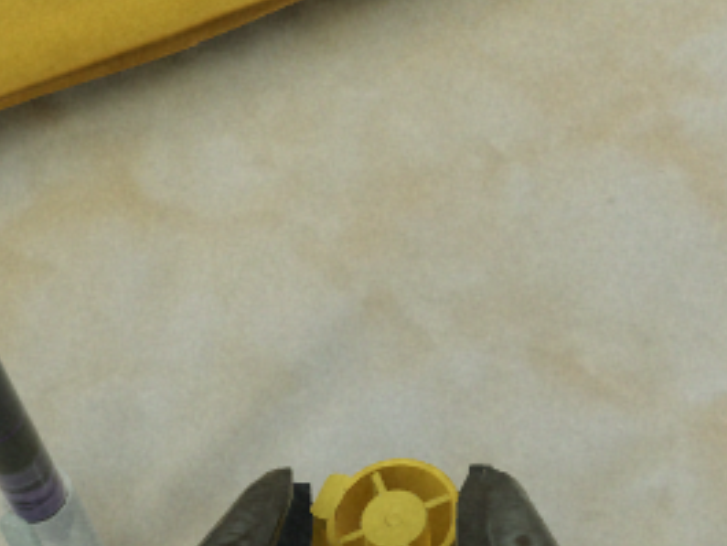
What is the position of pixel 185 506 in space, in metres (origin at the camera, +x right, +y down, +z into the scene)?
(-0.035, 0.045, 0.309)

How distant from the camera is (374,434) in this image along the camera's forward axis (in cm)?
31.4

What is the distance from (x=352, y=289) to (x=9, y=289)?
74 mm

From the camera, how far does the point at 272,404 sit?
12.58 inches

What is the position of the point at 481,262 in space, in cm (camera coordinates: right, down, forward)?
(2.5, -0.2, 33.3)

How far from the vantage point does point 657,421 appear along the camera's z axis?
0.311 metres

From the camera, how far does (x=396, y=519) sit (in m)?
0.137

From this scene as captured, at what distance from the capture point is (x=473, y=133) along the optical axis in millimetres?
351

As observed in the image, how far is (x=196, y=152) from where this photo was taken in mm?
354

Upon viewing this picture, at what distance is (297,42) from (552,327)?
0.314 feet

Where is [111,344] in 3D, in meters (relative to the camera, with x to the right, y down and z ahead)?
(-0.052, 0.015, 0.330)

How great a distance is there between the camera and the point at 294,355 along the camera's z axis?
0.325 metres

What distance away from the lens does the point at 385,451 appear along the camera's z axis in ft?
1.024

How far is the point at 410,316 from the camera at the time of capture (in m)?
0.328
